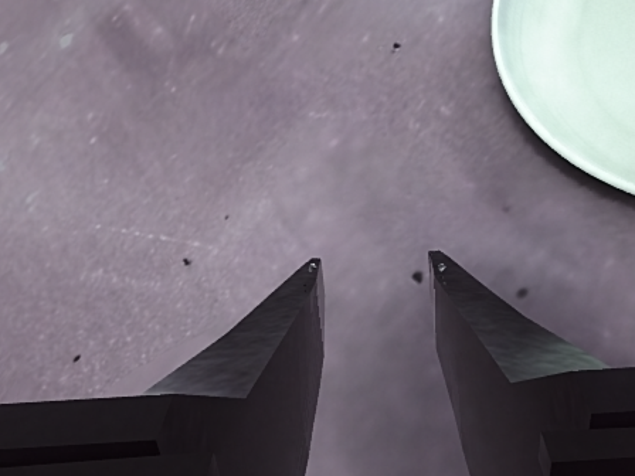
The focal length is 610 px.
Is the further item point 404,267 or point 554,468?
point 404,267

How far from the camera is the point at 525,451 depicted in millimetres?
77

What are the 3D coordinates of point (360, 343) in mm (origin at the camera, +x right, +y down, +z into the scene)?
(17, 40, 233)

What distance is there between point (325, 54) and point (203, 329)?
15.1 centimetres

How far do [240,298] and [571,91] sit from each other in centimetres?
16.4

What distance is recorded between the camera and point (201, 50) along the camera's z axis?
37.7 cm

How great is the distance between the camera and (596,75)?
0.729 feet

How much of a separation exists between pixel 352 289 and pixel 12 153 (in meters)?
0.299

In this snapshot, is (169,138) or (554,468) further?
(169,138)

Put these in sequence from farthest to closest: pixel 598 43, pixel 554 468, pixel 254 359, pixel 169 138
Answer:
1. pixel 169 138
2. pixel 598 43
3. pixel 254 359
4. pixel 554 468

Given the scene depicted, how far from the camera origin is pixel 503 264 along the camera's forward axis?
215 mm

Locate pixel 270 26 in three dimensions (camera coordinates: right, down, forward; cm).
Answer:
(-2.6, -12.1, 35.2)

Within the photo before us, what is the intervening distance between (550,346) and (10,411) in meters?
0.069

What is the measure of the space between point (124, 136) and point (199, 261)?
0.398 feet

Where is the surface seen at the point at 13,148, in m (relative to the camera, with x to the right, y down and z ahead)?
(-0.201, -0.061, 0.440)

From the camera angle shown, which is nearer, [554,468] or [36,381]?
[554,468]

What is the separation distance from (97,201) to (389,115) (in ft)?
0.597

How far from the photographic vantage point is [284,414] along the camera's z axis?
0.101 m

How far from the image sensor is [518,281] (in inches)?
8.24

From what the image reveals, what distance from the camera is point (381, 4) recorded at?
1.019ft

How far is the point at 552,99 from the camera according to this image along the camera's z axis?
220 millimetres

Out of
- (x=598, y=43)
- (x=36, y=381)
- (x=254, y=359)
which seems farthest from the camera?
(x=36, y=381)

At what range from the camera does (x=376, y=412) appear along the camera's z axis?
0.714 ft
